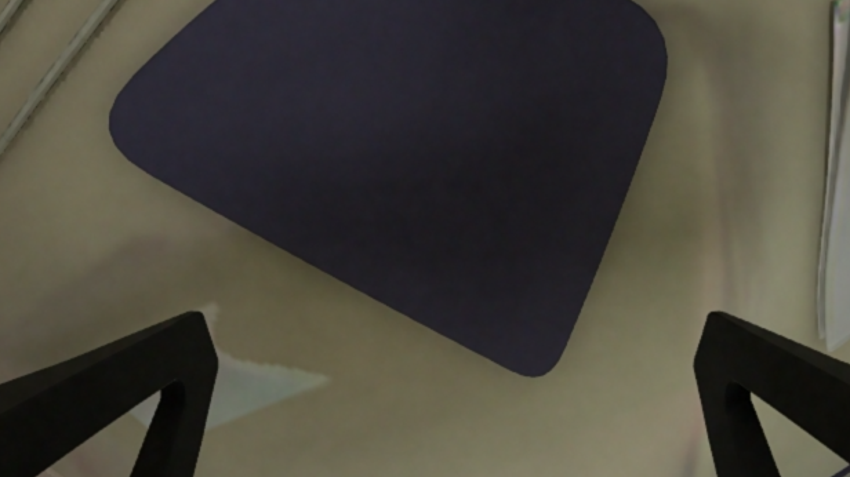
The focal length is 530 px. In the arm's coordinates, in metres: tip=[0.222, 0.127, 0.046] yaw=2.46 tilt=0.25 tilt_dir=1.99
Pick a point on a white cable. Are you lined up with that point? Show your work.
White cable: pixel (87, 29)
Going straight down, the gripper lands at: (417, 222)
Gap right in the image ≈ -0.068 m
Gap up in the image ≈ 0.061 m
Image right, in the arm's axes = (cos(yaw), sin(yaw)) = (cos(2.46), sin(2.46)) = (-0.777, 0.630)
Image up, in the arm's axes = (-sin(yaw), cos(yaw)) = (-0.630, -0.777)
Move = gap right * image right + gap up * image up = -0.068 * (-0.777, 0.630) + 0.061 * (-0.630, -0.777) = (0.014, -0.090) m
New position = tip + move = (0.222, 0.127) + (0.014, -0.090) = (0.236, 0.037) m
Length of the move = sqrt(0.014^2 + (-0.090)^2) = 0.091 m
Lined up (within 0.02 m)? 0.091 >= 0.02, so no
